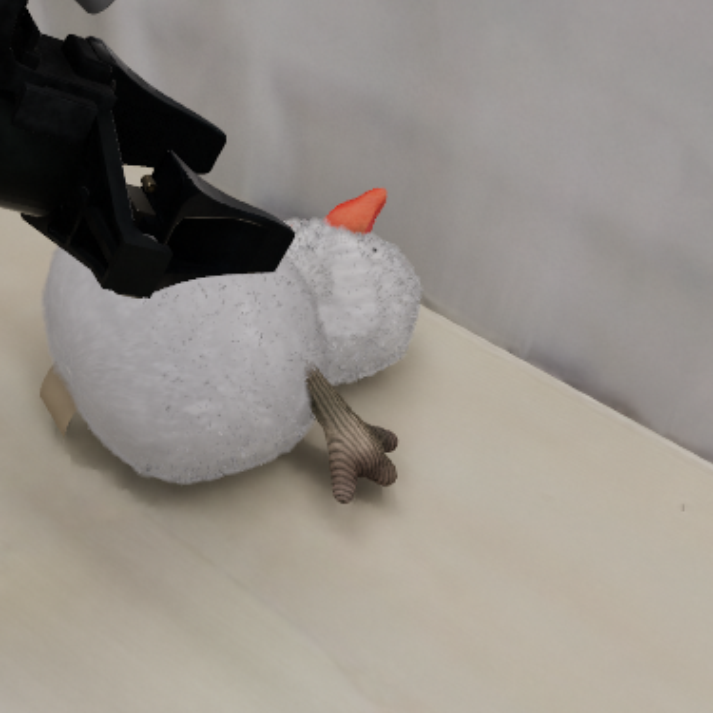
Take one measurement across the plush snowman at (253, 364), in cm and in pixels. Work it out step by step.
True size ≈ 20.4 cm
Edges: (44, 401), (414, 336)
Size in the image = √((414 - 44)² + (401 - 336)²) = 376 px
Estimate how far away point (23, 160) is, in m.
0.399
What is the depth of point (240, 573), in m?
0.572
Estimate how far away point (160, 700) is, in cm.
52.2
